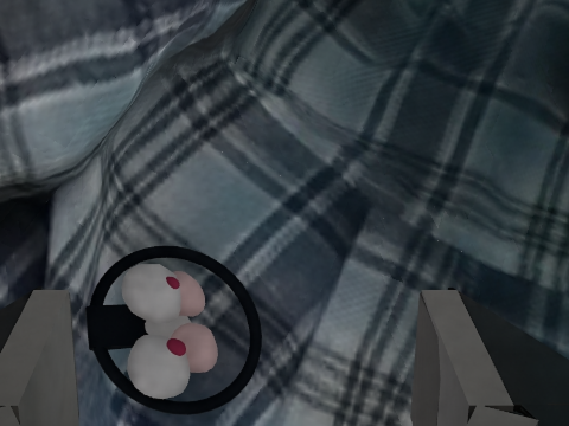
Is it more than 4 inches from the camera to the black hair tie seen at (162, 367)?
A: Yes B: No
A
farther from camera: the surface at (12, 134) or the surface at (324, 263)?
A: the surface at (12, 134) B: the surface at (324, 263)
B
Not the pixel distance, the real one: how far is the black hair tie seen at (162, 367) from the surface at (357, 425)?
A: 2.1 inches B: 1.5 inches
A
